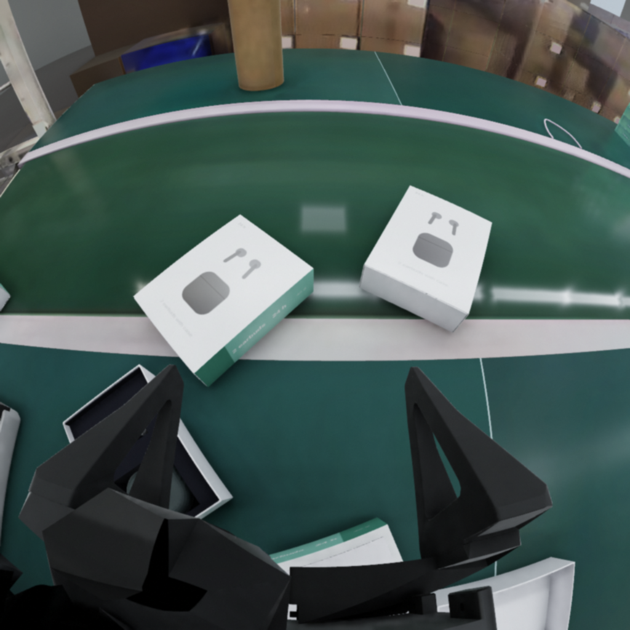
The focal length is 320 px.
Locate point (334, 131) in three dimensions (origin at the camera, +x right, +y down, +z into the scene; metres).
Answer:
(0.029, -0.277, 0.434)

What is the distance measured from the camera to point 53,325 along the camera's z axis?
0.915 feet

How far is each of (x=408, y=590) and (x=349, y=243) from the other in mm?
300

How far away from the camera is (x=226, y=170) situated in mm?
388

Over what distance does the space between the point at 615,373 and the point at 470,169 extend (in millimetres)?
337

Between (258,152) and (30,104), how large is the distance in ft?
2.439

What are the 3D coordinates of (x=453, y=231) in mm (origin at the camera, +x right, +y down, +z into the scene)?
(135, -81, 290)

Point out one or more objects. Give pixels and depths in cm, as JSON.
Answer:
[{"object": "tan hollow cylinder", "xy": [265, 24], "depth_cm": 39.2}]

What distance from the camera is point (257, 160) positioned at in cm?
39.8

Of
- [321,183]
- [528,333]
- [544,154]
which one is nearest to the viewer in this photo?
[528,333]

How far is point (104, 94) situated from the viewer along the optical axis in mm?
589

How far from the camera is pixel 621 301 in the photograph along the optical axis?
0.991 ft

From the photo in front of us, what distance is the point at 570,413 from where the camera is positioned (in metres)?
0.238

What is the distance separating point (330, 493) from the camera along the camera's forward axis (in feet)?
0.713

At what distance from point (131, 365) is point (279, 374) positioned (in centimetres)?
13.8

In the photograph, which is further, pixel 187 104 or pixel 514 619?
pixel 187 104

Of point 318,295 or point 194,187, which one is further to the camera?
point 194,187

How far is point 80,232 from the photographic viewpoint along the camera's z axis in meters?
0.345
